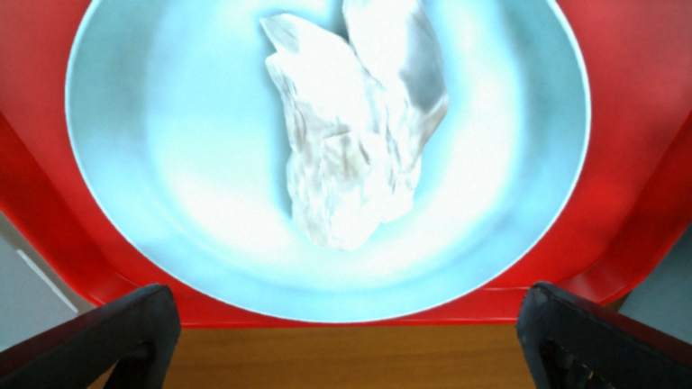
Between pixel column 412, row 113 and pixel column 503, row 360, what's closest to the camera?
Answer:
pixel column 412, row 113
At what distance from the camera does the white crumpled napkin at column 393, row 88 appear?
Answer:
around 0.123 meters
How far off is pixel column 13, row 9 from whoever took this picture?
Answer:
around 0.123 meters
